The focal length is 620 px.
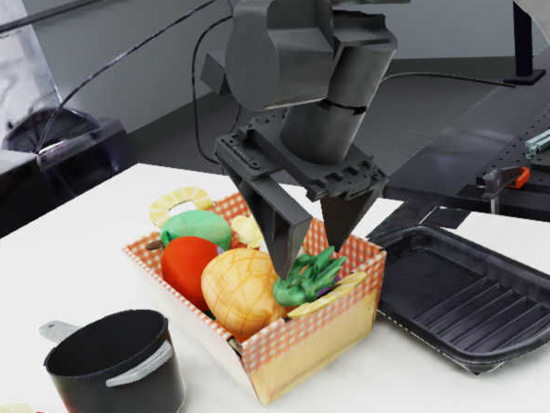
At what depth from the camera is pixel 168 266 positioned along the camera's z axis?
0.635 m

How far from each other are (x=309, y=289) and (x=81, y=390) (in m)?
0.213

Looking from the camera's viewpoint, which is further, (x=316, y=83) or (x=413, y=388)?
(x=413, y=388)

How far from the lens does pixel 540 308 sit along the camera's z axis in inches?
24.44

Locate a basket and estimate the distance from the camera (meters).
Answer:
[323, 326], 0.583 meters

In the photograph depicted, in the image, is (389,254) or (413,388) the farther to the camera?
(389,254)

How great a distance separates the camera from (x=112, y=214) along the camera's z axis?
1.061 meters

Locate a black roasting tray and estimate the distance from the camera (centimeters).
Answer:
(429, 298), 67.0 centimeters

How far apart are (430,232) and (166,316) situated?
334mm

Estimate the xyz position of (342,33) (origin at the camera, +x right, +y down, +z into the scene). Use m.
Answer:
(0.046, -0.116, 0.417)

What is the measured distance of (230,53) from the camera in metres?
0.413

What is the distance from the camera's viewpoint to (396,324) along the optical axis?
64.8 cm

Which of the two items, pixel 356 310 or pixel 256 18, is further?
pixel 356 310

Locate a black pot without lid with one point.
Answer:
(116, 368)

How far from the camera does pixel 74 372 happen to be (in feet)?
2.001

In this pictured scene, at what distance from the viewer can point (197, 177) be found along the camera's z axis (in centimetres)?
113.1

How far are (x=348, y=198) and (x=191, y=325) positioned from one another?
0.231 metres

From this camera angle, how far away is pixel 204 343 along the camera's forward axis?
631 mm

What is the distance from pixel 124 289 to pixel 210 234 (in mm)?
196

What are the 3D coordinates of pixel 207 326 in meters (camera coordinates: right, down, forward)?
(-0.060, 0.106, 0.550)
